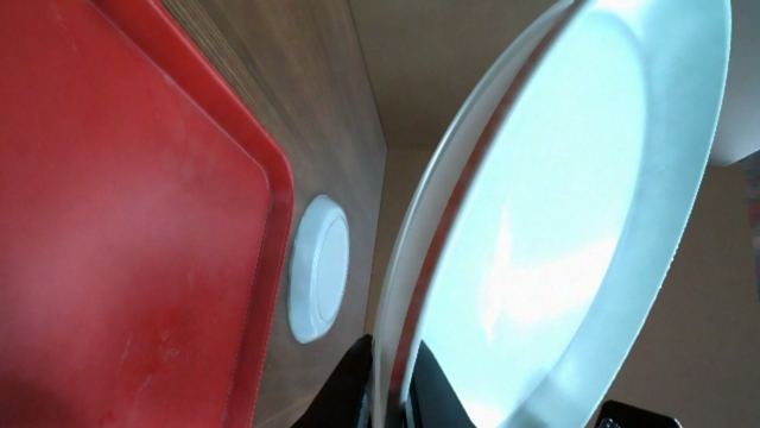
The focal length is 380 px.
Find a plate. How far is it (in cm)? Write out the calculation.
Pixel: (320, 258)
Edges: (307, 342), (328, 196)
Size in pixels = sqrt((328 - 307)**2 + (342 - 196)**2) = 148 px
Real size ~ 17.2 cm
Depth = focal length * real size / size in pixels = 380 * 17.2 / 148 = 44.2 cm
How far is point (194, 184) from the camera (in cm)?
23.0
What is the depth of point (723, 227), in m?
0.832
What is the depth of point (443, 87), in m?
0.679
